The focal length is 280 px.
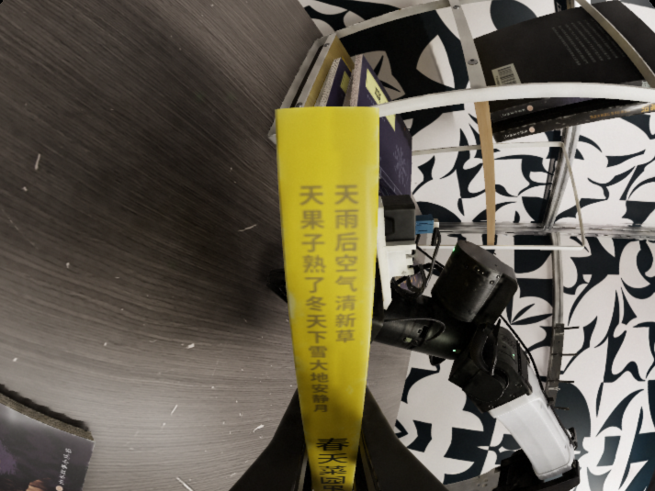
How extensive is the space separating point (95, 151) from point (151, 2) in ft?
0.464

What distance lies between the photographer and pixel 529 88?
0.135 metres

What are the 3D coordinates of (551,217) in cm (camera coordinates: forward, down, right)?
(64.8, -8.5, 66.4)

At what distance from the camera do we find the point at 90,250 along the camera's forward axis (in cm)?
13.5

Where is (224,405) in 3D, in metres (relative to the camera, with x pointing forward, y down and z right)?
(0.223, 0.150, -0.097)

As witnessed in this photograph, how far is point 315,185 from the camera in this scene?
33 mm

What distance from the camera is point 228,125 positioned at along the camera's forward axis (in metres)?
0.228

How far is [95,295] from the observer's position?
5.41 inches

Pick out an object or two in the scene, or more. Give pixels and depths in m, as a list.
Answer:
- wooden shelf [430,100]: 0.178 m
- yellow book [343,206]: 0.034 m

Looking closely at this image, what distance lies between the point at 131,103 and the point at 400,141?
325 mm

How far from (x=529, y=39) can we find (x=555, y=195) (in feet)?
1.736

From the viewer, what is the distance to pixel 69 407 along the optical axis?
0.107 meters

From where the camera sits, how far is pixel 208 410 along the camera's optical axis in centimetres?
20.6

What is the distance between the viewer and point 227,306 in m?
0.234

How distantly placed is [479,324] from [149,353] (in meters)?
0.282

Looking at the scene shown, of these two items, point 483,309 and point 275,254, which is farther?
point 275,254

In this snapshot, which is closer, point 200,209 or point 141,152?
point 141,152

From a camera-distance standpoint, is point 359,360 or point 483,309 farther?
point 483,309
